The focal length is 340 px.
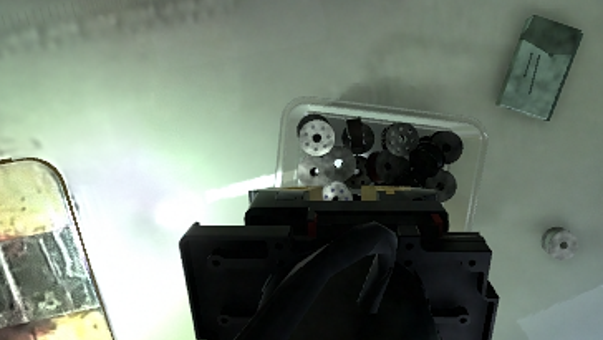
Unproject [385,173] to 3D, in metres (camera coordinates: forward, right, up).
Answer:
(0.199, 0.054, -0.002)

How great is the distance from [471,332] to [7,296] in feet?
1.000

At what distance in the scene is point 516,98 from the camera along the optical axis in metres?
0.202

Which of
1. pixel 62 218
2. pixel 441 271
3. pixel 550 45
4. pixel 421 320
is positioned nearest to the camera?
pixel 421 320

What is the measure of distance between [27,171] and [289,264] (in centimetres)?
23.0

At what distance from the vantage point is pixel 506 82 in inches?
7.98

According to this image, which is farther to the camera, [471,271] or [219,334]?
[219,334]

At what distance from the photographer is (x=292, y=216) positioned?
123 millimetres

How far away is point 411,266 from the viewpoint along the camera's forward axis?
0.337 feet

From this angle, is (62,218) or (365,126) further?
(62,218)

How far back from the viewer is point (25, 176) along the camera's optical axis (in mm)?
253

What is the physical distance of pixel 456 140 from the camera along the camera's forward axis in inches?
7.78

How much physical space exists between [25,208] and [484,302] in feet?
0.946

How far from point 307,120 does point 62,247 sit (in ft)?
0.639

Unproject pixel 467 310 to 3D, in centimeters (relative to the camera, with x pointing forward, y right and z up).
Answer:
(11.1, 5.9, -4.9)

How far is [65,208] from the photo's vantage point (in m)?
0.254

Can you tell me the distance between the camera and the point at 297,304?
0.134ft

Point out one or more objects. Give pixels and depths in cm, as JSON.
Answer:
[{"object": "small grey packet", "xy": [549, 73], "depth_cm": 19.7}]
